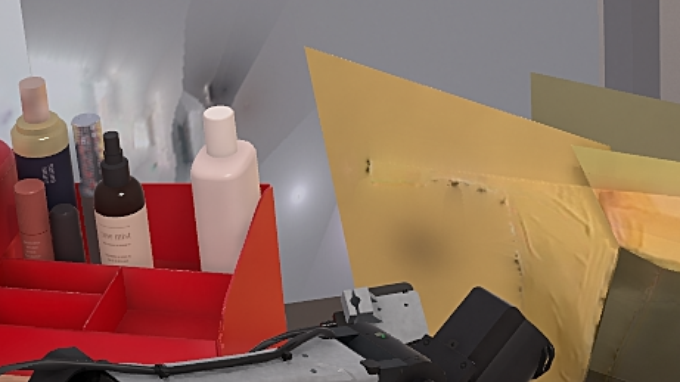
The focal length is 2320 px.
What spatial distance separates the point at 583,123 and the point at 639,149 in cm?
6.6

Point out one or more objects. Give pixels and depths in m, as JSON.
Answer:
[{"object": "dusty pink tube", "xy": [27, 216], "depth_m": 1.938}, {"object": "yellow-orange paper", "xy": [671, 235], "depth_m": 2.151}, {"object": "white bottle", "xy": [230, 192], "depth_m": 1.885}, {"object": "dark bottle", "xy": [118, 223], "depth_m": 1.919}]

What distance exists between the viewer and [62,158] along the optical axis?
195.0cm

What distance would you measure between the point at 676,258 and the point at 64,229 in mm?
584

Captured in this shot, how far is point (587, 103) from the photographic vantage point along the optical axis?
2313mm

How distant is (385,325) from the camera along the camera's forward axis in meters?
1.650

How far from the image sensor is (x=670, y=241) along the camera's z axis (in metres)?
2.153

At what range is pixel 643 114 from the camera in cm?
228.6

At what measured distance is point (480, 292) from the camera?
156.9 cm

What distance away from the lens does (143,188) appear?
1.989 metres

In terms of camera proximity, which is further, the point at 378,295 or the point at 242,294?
the point at 242,294

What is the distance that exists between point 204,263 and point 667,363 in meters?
0.522

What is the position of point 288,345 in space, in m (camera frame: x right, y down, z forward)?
(-0.032, 0.097, 1.457)

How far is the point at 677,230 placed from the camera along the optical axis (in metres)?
2.146

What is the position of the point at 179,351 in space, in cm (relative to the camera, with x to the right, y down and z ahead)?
(-12.7, 12.7, 184.6)

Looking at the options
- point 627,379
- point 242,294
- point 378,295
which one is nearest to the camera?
point 378,295

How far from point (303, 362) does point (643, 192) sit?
2.476 ft

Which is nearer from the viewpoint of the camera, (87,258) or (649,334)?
(87,258)
